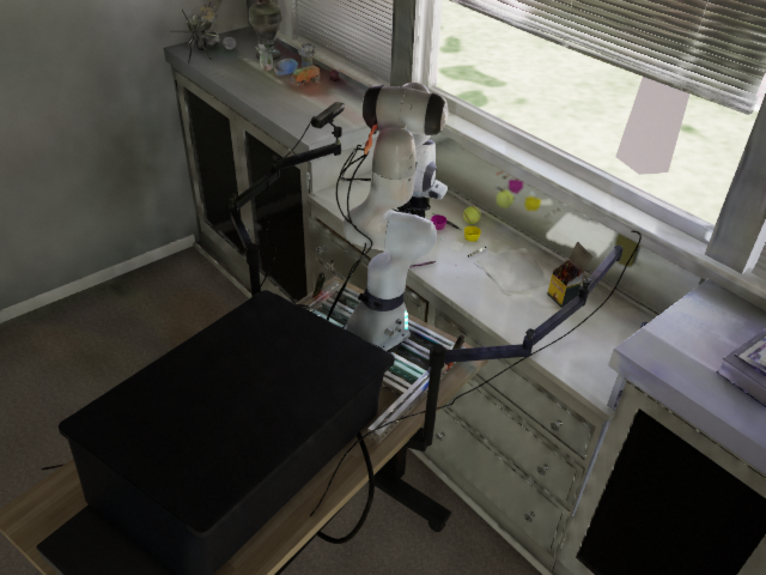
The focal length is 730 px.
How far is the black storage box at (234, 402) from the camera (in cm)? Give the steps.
Real span ~ 69.8 cm
Edge pixels: (111, 523), (322, 317)
Apparent span = sqrt((322 - 111)**2 + (523 - 317)**2) = 295 px
Distance from the camera = focal length * real span / apparent span = 730 * 69.8 / 295 = 172.7 cm
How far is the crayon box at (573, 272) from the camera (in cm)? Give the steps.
Real span ~ 19.3 cm
Edge pixels: (552, 299), (589, 253)
Apparent span = sqrt((589 - 552)**2 + (299 - 253)**2) = 59 px
Distance from the camera = focal length * real span / apparent span = 730 * 19.3 / 59 = 238.8 cm
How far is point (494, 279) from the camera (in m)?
2.382
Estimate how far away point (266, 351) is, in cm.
182.5
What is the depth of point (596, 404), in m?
1.976
